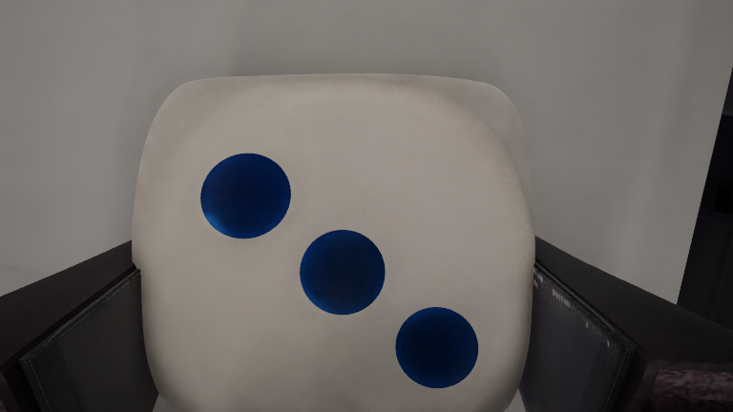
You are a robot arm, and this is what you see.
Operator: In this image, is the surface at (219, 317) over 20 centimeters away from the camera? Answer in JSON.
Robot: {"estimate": false}
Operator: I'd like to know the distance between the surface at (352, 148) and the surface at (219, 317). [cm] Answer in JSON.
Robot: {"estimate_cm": 4.2}
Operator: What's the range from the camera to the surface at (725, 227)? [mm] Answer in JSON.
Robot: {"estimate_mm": 875}
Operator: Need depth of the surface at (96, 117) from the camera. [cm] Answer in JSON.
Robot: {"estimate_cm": 20.7}
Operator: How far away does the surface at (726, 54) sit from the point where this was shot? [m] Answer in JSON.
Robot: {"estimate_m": 0.203}
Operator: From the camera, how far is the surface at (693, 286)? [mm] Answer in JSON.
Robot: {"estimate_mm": 884}
